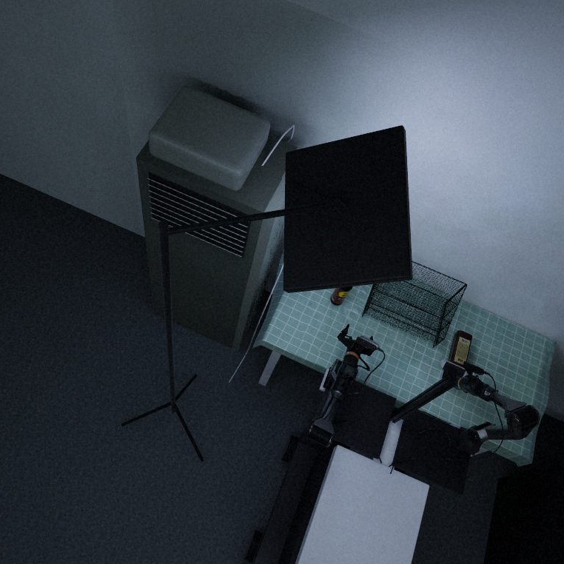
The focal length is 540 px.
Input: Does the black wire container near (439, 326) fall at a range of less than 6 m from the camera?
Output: Yes
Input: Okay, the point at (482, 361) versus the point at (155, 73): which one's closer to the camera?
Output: point at (155, 73)
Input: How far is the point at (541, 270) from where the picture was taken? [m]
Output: 2.19
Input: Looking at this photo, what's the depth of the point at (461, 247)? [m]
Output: 2.26
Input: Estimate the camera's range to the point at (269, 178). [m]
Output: 1.92
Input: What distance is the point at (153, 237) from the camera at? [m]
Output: 2.30
